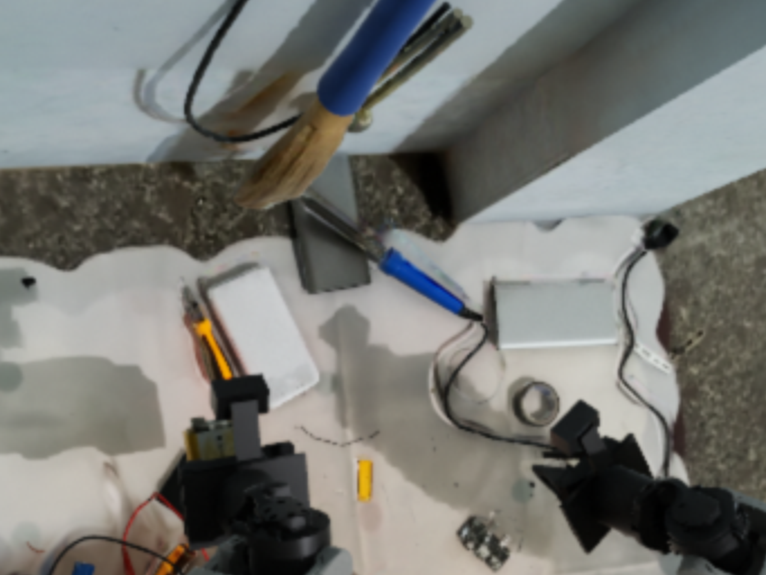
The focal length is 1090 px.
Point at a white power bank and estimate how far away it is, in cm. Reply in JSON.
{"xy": [290, 362], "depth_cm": 109.5}
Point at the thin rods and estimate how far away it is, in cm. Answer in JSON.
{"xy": [439, 43], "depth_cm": 77.3}
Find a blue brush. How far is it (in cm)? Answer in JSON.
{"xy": [340, 95], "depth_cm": 80.6}
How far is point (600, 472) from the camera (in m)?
0.982
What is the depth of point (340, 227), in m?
1.116
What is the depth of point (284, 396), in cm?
109.0
